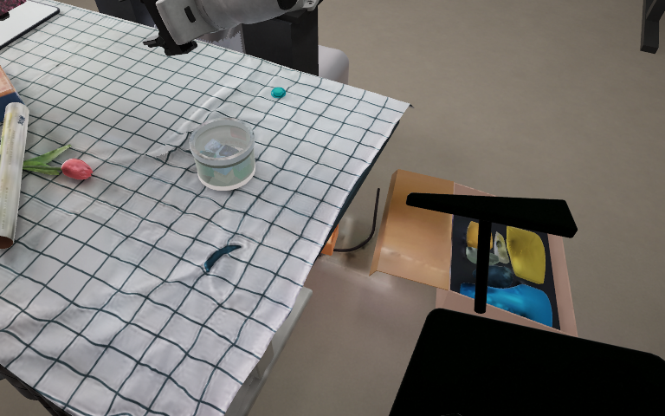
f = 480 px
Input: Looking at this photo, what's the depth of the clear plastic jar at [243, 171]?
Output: 77.4 cm
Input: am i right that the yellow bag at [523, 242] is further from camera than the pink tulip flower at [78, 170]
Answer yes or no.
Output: yes
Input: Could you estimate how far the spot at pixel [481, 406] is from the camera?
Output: 83.8 cm
